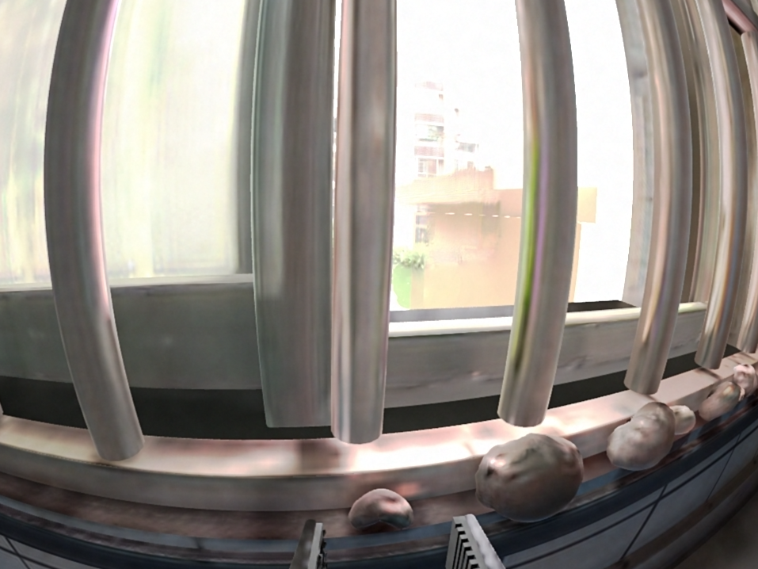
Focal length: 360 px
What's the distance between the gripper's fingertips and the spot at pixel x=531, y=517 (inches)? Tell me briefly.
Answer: The spot at pixel x=531, y=517 is 2.6 inches away.
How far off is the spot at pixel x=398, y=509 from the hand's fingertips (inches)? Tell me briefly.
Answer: roughly 1.2 inches
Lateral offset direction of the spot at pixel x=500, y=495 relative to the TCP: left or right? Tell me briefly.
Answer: Looks like right.
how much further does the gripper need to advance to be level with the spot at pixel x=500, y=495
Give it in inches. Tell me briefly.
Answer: Something like 1.0 inches.
